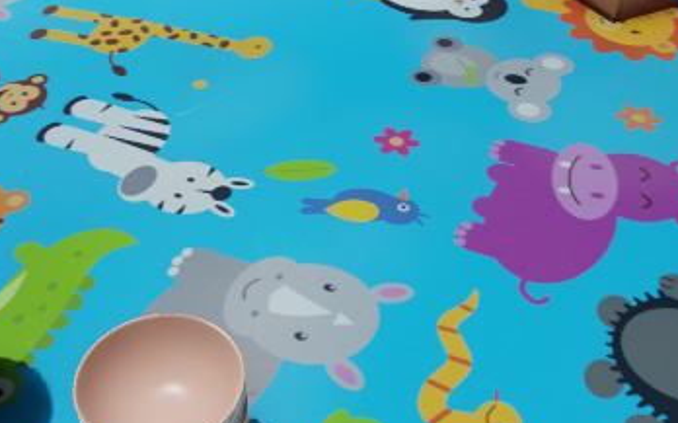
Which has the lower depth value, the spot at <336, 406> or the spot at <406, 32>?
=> spot at <336, 406>
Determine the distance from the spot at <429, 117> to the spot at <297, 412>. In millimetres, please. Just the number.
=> 281
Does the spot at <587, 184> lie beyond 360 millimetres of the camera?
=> yes
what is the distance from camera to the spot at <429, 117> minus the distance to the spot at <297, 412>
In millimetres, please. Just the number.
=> 197
